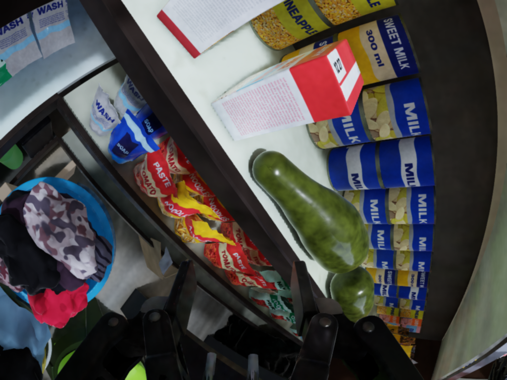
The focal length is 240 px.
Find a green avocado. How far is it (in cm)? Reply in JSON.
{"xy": [333, 214], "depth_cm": 21.5}
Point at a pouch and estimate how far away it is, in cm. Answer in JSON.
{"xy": [124, 150], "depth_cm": 33.3}
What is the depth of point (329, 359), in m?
0.065
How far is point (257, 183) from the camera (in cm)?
22.4
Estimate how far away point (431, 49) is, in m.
0.190
